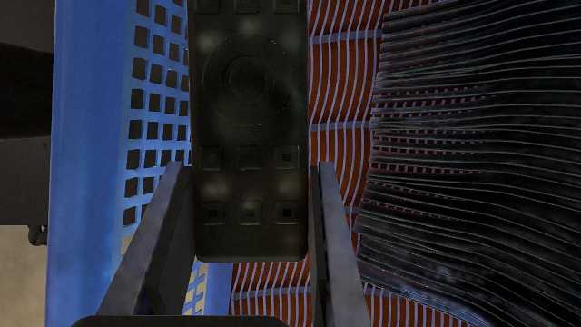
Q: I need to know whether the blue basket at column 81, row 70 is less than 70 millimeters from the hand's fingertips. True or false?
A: False
